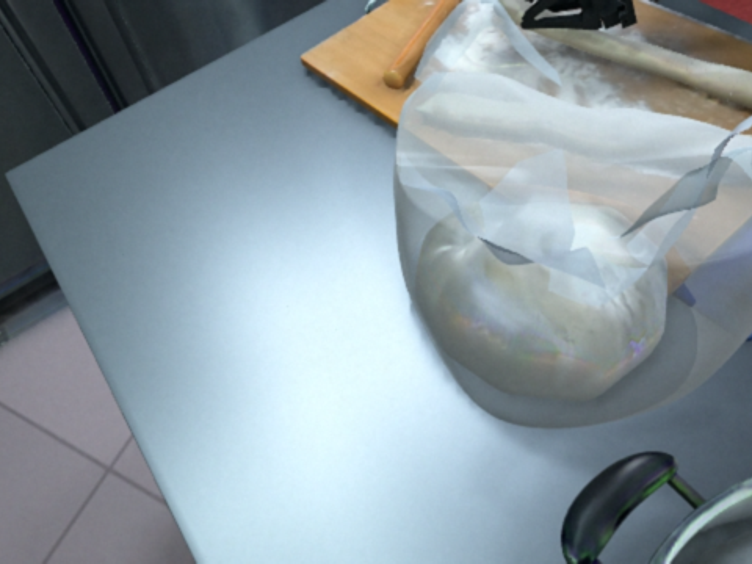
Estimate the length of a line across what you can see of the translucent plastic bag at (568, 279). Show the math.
Physical size ≈ 24.9 cm
Endpoints: (507, 422), (642, 109)
Apparent size = √((642 − 507)² + (422 − 109)²) = 341 px
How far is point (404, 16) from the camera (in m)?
0.76
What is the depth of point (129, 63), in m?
1.33
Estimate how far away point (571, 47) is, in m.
0.69
